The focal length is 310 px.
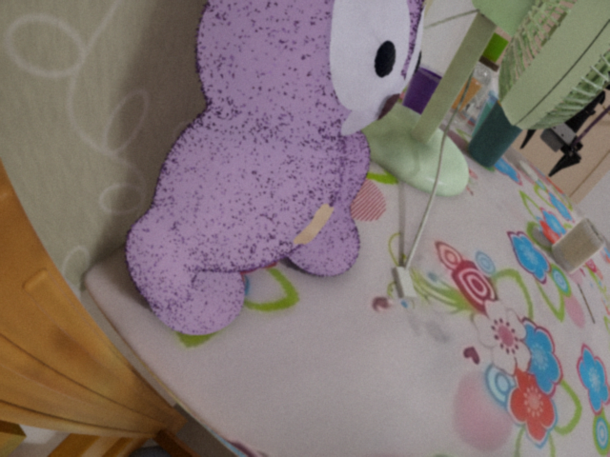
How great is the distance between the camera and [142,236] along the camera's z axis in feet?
0.385

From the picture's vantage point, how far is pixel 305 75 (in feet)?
0.274

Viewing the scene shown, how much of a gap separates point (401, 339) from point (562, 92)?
208 mm

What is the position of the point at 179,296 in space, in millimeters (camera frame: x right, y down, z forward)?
(-59, 32, 134)

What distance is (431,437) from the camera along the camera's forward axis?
147 millimetres

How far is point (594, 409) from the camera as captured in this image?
0.603 feet

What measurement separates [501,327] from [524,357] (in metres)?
0.039

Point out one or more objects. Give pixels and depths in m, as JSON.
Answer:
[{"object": "purple plush toy", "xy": [293, 56], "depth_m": 0.078}]

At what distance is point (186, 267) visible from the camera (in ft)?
0.415

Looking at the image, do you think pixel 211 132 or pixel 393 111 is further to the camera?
pixel 393 111

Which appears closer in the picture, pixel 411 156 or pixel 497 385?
pixel 497 385

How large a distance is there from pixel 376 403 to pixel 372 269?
96mm

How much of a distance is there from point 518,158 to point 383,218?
505 millimetres

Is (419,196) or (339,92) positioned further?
(419,196)

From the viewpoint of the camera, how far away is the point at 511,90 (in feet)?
0.625

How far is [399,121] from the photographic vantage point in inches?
13.90

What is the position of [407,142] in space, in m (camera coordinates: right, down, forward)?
(0.116, -0.097, 0.324)

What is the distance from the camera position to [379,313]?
197 millimetres
